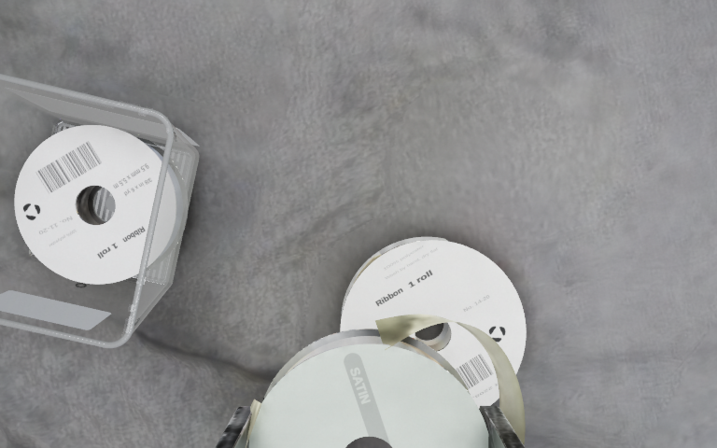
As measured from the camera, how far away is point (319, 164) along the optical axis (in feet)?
0.931

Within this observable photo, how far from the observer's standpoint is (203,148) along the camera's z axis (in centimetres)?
28.2

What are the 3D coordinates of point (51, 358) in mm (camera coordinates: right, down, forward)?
(-173, 76, 288)

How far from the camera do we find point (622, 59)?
0.284 meters

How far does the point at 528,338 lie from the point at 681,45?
0.604ft

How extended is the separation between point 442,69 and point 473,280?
0.382ft

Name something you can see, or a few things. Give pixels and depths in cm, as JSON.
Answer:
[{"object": "white ribbon spool", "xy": [107, 157], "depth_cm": 25.8}]

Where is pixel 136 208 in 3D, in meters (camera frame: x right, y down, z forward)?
(-0.113, -0.008, 0.260)

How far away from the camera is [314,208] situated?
0.927 feet

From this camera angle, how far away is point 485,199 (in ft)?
0.940

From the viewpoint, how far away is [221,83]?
281mm

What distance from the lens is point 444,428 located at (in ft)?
0.559

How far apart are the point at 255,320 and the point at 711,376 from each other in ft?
0.870

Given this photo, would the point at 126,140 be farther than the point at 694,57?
No

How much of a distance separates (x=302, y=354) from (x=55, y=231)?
0.521 feet

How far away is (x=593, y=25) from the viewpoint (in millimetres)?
282
